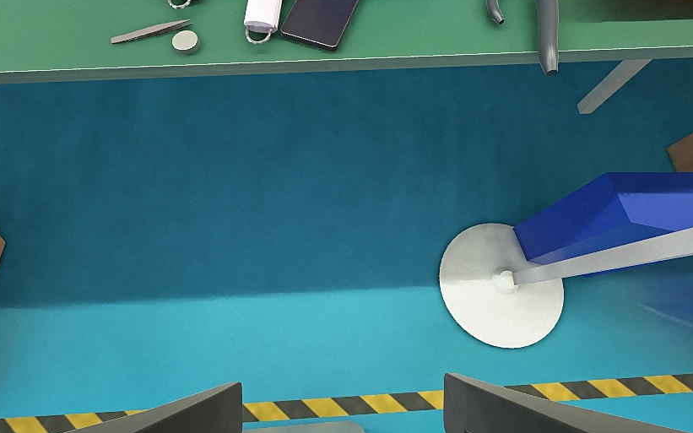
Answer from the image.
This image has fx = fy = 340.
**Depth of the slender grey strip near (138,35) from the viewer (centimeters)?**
Approximately 41.0 centimeters

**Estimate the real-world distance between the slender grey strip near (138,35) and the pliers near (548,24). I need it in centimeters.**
Approximately 49.4 centimeters

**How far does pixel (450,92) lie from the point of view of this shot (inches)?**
Approximately 50.0 inches

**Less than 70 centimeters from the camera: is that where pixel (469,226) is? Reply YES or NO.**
NO

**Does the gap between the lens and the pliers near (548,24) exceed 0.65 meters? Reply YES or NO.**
NO

